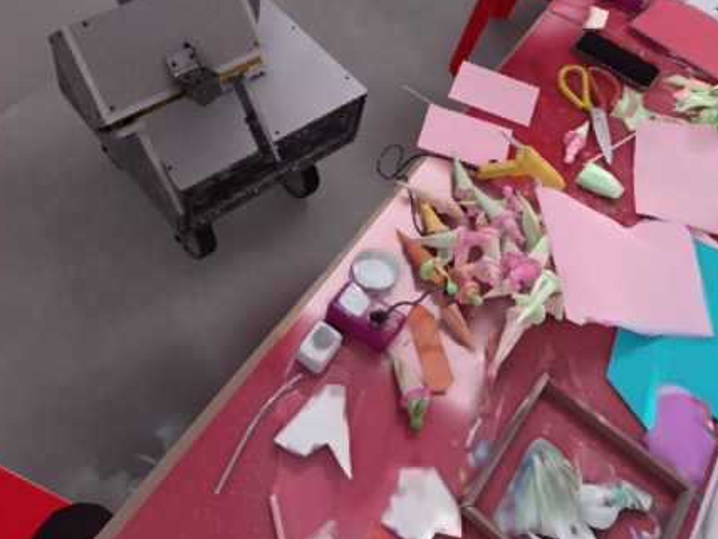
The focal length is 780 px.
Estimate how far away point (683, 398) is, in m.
1.073
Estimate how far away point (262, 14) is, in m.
1.923
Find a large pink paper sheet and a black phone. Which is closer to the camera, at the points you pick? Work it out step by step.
Large pink paper sheet: pixel (596, 262), depth: about 113.7 cm
Black phone: pixel (628, 73), depth: about 148.8 cm
Comparison: 113.7 < 148.8
Closer to the camera: large pink paper sheet
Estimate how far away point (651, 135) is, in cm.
137.4
